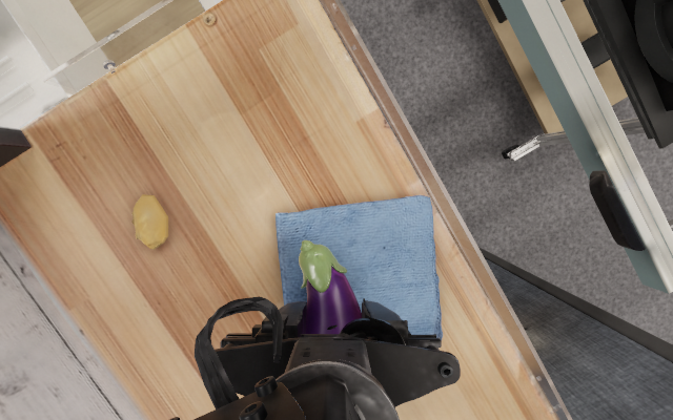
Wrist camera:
[request] Can you tell how far the spot at (212, 105) is from the camera? Tell me briefly.
[reply] Around 20.8 centimeters.
[request] Give me the depth of the spot at (392, 23). Tell me briefly.
[reply] Roughly 77.3 centimeters.
[request] Any idea how far the spot at (212, 105) is from the spot at (271, 60)? Tell me briefly.
[reply] Around 4.7 centimeters.
